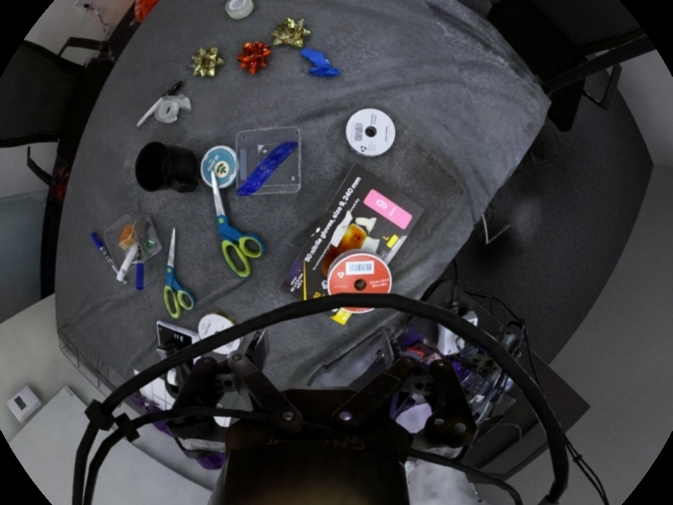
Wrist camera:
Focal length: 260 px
Query: How much distance separates the camera from the point at (414,73)?
Result: approximately 38.7cm
Query: Is the gap between the camera and the point at (272,259) smaller than 20cm?
Result: no
Query: Estimate the camera's range to the white ribbon spool seen at (376,119).
Result: approximately 39.5cm
Query: Of the point at (571,125) and the clear tray seen at (143,239), which has the smaller depth?
Result: the clear tray seen at (143,239)
Query: Compare the depth of the point at (492,288) and the point at (449,25); which is closer to the camera?
Result: the point at (449,25)
Query: Is the black mug seen at (175,172) nearer to the camera than the point at (464,273), or the other way round?
Result: the black mug seen at (175,172)
Query: Distance between the clear tray seen at (143,239) and the white ribbon spool seen at (376,119) please
Result: approximately 48.3cm
Query: Depth of the point at (172,463) from the viewer?
Result: approximately 57.4cm
